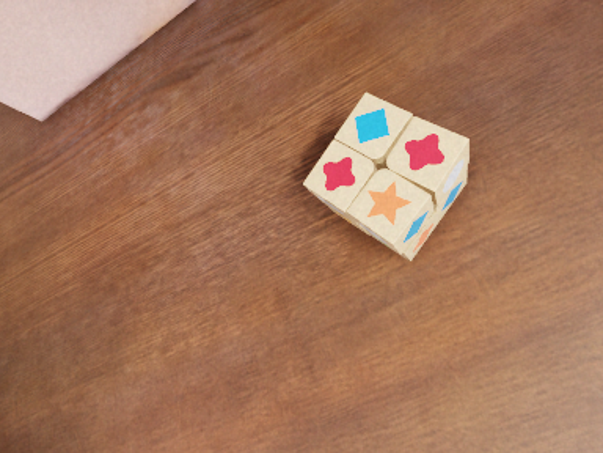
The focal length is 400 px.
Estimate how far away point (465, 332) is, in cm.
18.2
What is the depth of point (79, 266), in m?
0.287
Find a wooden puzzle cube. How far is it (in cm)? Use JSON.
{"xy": [401, 176], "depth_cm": 15.9}
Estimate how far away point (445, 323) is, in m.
0.187
